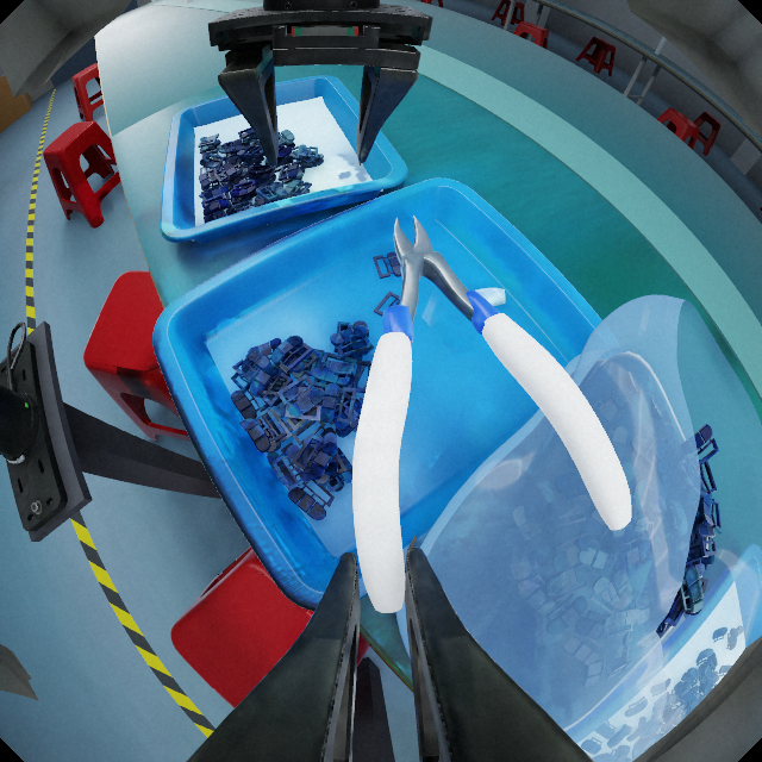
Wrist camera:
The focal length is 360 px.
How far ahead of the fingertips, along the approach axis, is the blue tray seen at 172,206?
0.282 m.
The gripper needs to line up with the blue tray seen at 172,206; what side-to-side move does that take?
Probably 0.214 m to the left.
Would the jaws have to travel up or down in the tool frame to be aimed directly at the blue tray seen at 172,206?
It's up.
